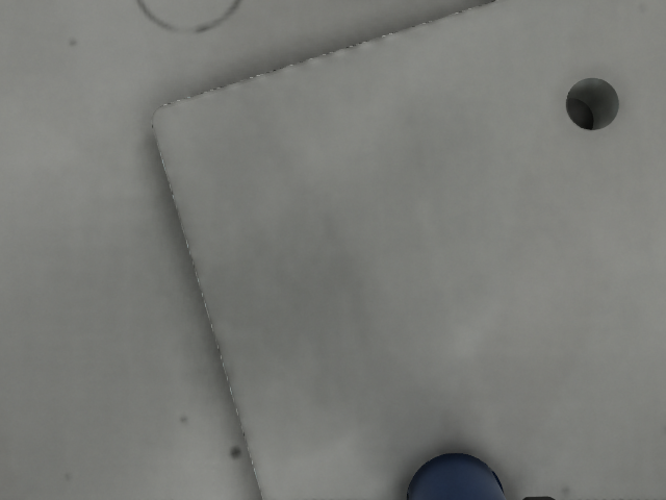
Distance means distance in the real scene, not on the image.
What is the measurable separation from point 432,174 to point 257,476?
0.201 feet

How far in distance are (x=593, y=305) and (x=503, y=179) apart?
0.027m

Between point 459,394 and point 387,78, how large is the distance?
0.057 m

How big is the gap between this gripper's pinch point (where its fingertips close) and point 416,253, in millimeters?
46

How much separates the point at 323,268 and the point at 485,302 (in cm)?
2.9

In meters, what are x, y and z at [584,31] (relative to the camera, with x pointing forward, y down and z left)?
(0.124, -0.038, -0.044)

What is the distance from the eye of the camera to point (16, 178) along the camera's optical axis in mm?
143

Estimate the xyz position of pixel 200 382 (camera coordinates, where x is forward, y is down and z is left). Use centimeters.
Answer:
(13.9, 2.6, 2.6)

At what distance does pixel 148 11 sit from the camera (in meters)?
0.142

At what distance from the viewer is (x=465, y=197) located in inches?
4.88

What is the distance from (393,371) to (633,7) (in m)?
0.076

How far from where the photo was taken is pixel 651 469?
4.75 inches

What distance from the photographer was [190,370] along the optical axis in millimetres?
140

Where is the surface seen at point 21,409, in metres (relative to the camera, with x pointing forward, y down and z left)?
(0.141, 0.031, 0.061)

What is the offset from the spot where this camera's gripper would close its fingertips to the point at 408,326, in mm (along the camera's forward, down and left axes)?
(19, -29, 5)

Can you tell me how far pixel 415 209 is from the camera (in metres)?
0.124

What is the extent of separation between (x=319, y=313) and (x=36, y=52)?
0.078m

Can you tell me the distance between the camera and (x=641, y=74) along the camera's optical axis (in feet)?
0.403

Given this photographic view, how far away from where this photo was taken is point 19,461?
14.1cm

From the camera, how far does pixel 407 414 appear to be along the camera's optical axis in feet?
0.405

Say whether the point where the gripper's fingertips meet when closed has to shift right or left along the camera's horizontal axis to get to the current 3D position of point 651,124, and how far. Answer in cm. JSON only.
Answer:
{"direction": "right", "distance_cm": 3.7}
